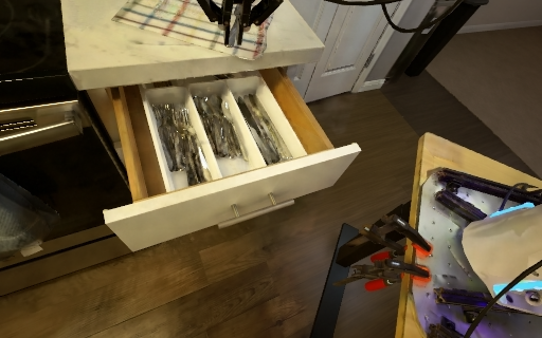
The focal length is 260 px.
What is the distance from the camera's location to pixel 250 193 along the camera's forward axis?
18.65 inches

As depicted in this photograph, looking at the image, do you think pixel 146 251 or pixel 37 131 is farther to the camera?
pixel 146 251

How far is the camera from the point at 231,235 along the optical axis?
1.237 m

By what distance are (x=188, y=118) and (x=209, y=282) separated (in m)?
0.793

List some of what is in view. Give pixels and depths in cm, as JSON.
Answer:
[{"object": "white cutlery tray", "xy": [238, 85], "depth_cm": 65.9}, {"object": "silverware", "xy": [250, 108], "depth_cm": 66.5}]

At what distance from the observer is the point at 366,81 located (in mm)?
1956

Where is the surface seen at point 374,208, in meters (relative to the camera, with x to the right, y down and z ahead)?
(0.581, 0.223, 1.467)

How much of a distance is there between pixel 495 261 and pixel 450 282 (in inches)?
3.60

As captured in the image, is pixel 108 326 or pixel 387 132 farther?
pixel 387 132

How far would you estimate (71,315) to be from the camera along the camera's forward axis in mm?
967

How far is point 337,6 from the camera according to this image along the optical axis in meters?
1.256

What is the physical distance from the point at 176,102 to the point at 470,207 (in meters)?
0.718

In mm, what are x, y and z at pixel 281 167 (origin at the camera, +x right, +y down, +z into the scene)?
(18, -3, 460)

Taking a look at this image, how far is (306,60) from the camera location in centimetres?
59.0

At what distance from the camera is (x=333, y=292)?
110.1 centimetres

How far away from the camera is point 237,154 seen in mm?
578

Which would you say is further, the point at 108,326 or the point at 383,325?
the point at 383,325

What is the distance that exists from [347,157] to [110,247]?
36.59 inches
